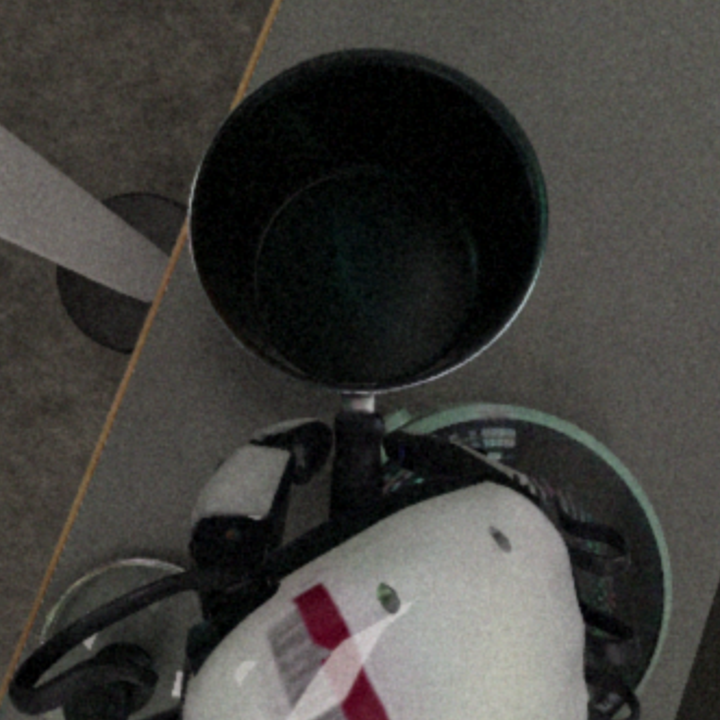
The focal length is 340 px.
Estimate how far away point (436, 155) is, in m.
0.235
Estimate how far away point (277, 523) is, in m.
0.108
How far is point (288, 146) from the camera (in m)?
0.226
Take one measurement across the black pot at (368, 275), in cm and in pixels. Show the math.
Real size ~ 19.0 cm
Edges: (232, 337), (539, 164)
Apparent size = sqrt((539 - 232)**2 + (337 - 164)**2) = 352 px
